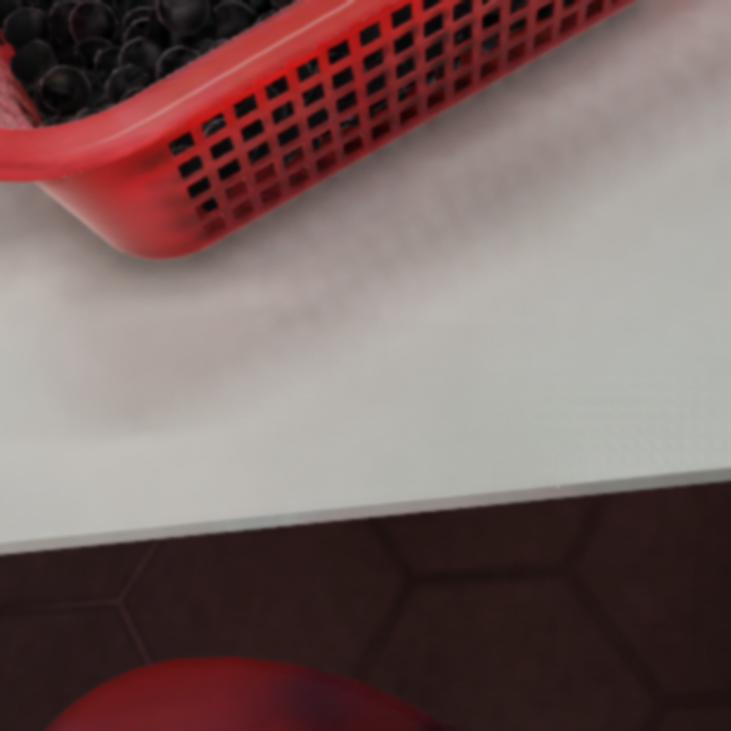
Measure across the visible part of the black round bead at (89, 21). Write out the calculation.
Physical size ≈ 1.7 cm
Endpoints: (69, 21), (116, 21)
Apparent size = 116 − 69 = 47 px
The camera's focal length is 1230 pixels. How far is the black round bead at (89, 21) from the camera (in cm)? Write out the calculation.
Depth = focal length × physical size ÷ apparent size = 1230 × 1.7 ÷ 47 = 44.5 cm
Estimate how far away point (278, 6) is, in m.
0.402
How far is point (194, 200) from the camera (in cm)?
39.0
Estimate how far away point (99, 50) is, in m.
0.451
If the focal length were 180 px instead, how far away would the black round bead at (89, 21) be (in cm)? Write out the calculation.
Depth = focal length × physical size ÷ apparent size = 180 × 1.7 ÷ 47 = 6.5 cm
